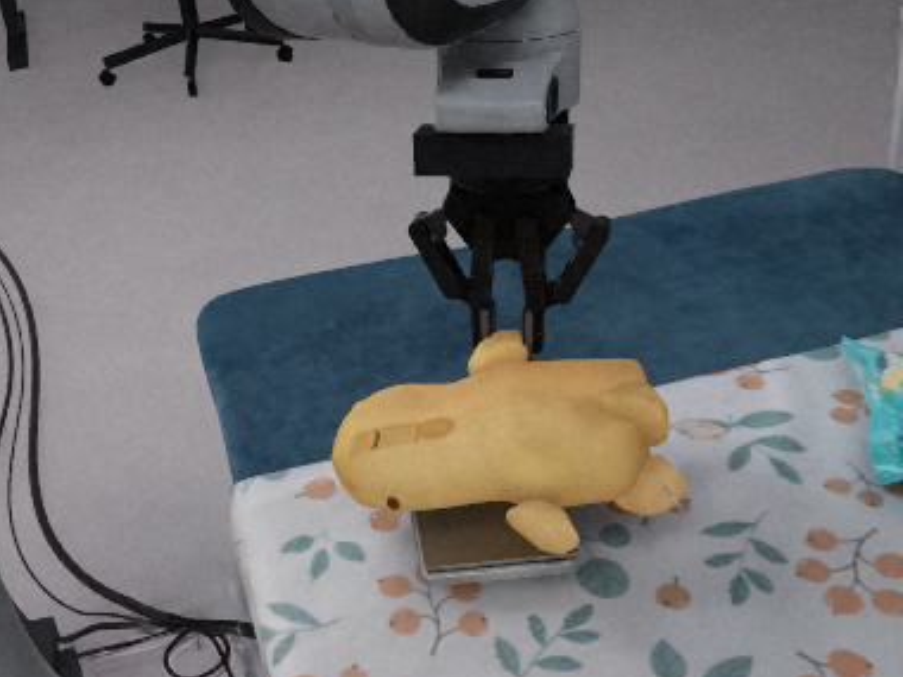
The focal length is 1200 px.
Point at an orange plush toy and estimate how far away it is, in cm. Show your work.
Pixel: (474, 454)
Opposite edges: (363, 399), (686, 479)
Apparent size = √((686 - 363)² + (479 - 399)²) = 333 px
Real size ≈ 20.2 cm
Distance = focal length · real size / apparent size = 1200 · 20.2 / 333 = 72.8 cm
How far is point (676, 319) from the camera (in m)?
0.995
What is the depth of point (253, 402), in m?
0.973
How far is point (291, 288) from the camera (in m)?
1.125
